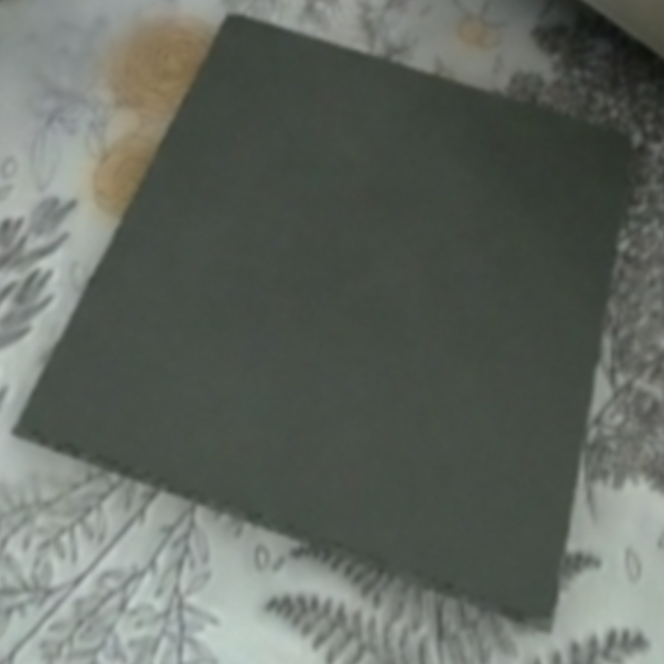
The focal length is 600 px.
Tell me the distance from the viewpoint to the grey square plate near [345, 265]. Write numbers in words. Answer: One hundred fifty-three millimetres.
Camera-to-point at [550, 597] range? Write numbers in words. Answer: One hundred forty-two millimetres.
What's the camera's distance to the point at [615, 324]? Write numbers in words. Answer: One hundred seventy-five millimetres.
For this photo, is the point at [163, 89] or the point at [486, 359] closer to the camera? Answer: The point at [486, 359].
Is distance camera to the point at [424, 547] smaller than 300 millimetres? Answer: Yes.
